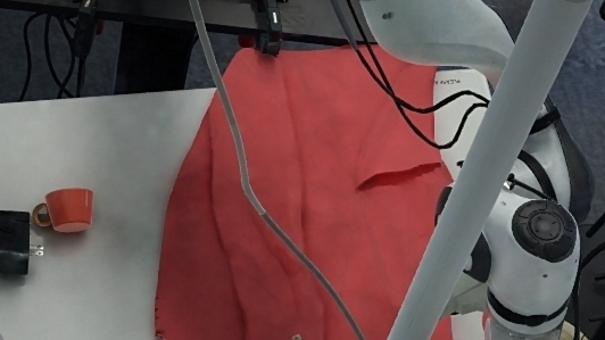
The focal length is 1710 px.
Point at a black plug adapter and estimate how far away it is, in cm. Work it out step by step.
Position in the image: (14, 250)
Edges: (13, 273), (15, 211)
Apparent size = √((15 − 13)² + (273 − 211)²) = 62 px
True size ≈ 7.3 cm
Distance = focal length × true size / apparent size = 1710 × 7.3 / 62 = 201.3 cm
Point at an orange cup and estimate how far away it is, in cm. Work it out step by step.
Position in the image: (68, 210)
Edges: (33, 209), (92, 209)
Apparent size = 92 − 33 = 59 px
True size ≈ 7.5 cm
Distance = focal length × true size / apparent size = 1710 × 7.5 / 59 = 217.4 cm
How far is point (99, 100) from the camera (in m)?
2.16
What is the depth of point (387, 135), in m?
2.21
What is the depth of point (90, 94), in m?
3.00
